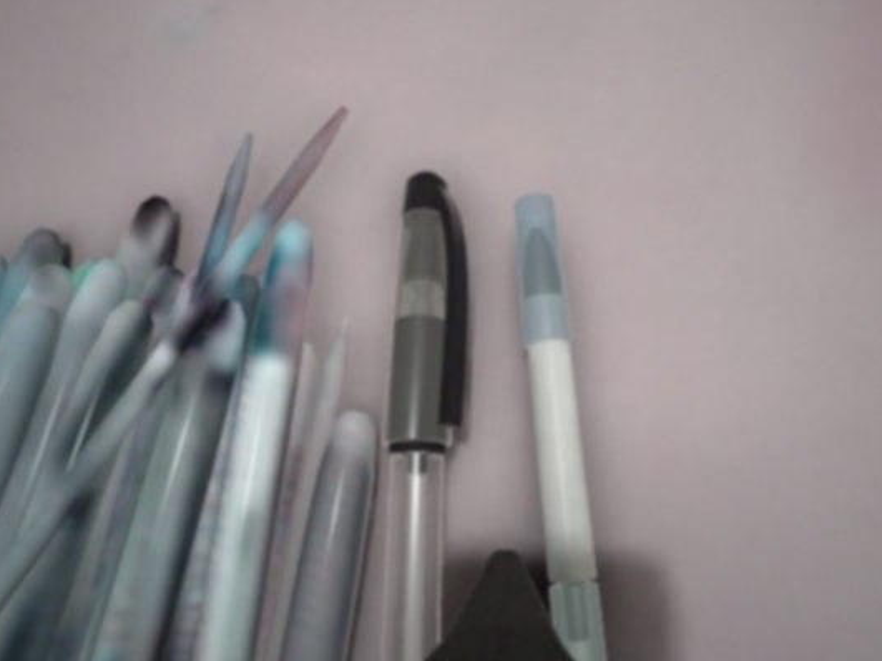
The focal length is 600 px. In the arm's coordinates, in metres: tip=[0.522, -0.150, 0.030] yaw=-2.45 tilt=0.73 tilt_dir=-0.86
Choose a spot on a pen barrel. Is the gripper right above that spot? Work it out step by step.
Pen barrel: at (555, 386)
Spot straight below the gripper: (505, 574)
Offset right in the image ≈ 0.008 m
Offset up in the image ≈ 0.035 m
Image right, in the arm's axes = (cos(yaw), sin(yaw)) = (cos(-2.45), sin(-2.45)) = (-0.770, -0.638)
Image up, in the arm's axes = (-sin(yaw), cos(yaw)) = (0.638, -0.770)
Move = offset right * image right + offset up * image up = 0.008 * (-0.770, -0.638) + 0.035 * (0.638, -0.770) = (0.016, -0.032) m
Target = tip + move = (0.522, -0.150) + (0.016, -0.032) = (0.538, -0.182) m
Length of the move = sqrt(0.016^2 + (-0.032)^2) = 0.036 m
Lined up (within 0.02 m)? 0.036 >= 0.02, so no
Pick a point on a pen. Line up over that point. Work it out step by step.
Pen: at (274, 402)
Spot straight below the gripper: (505, 574)
Offset right in the image ≈ -0.043 m
Offset up in the image ≈ 0.028 m
Image right, in the arm's axes = (cos(yaw), sin(yaw)) = (cos(-2.45), sin(-2.45)) = (-0.770, -0.638)
Image up, in the arm's axes = (-sin(yaw), cos(yaw)) = (0.638, -0.770)
Move = offset right * image right + offset up * image up = -0.043 * (-0.770, -0.638) + 0.028 * (0.638, -0.770) = (0.051, 0.006) m
Target = tip + move = (0.522, -0.150) + (0.051, 0.006) = (0.573, -0.144) m
Length of the move = sqrt(0.051^2 + 0.006^2) = 0.051 m
Lined up before the move (within 0.02 m)? 0.051 >= 0.02, so no
